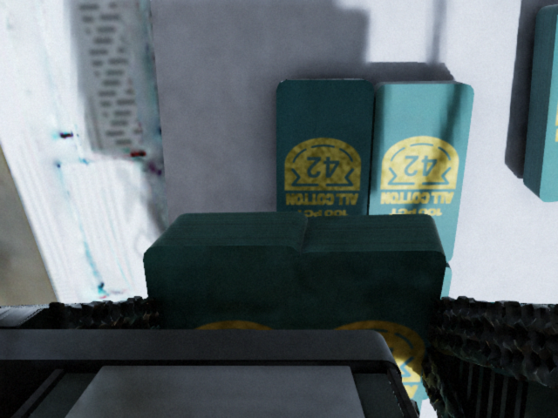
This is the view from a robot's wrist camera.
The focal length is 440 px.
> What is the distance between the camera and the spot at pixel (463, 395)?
Somewhere near 111 millimetres.
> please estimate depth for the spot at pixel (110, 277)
That's 237 millimetres.
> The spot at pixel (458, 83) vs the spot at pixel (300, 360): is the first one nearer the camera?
No
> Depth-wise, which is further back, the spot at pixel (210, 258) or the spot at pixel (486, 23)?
The spot at pixel (486, 23) is deeper.
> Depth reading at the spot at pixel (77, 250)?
Approximately 231 millimetres.
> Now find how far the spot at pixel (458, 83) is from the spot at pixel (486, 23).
It comes to 34 millimetres.
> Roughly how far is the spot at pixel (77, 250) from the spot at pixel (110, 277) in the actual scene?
Around 22 millimetres.
